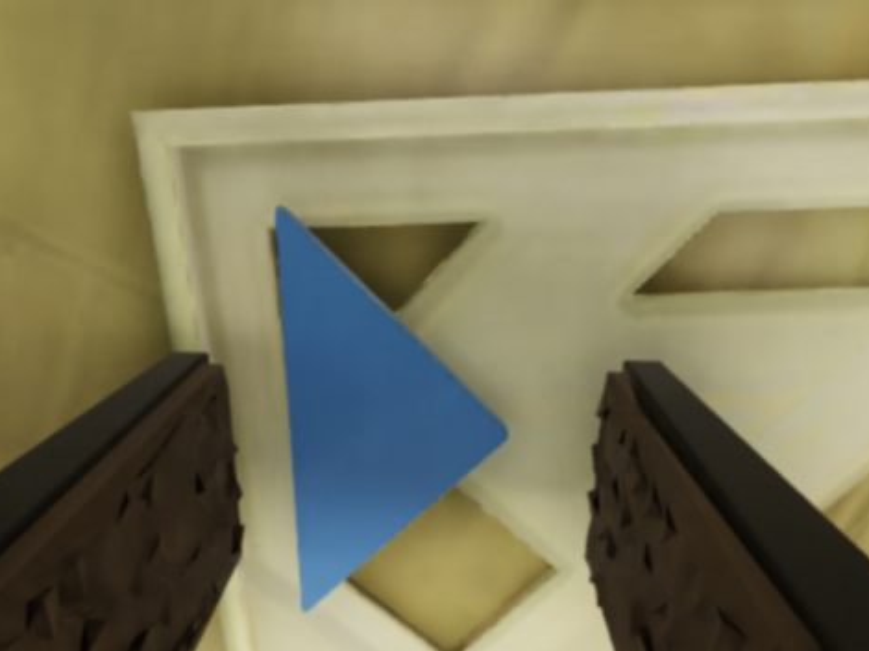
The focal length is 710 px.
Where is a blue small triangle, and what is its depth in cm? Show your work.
Position in the image: (350, 374)
Edges: (288, 409), (478, 396)
Span in the image = sqrt((478 - 288)**2 + (409 - 396)**2) = 190 px
Real span ~ 2.5 cm
Distance = focal length * real span / span in the image = 710 * 2.5 / 190 = 9.3 cm
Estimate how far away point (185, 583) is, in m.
0.066
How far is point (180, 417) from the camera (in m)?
0.065
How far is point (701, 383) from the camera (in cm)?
9.4
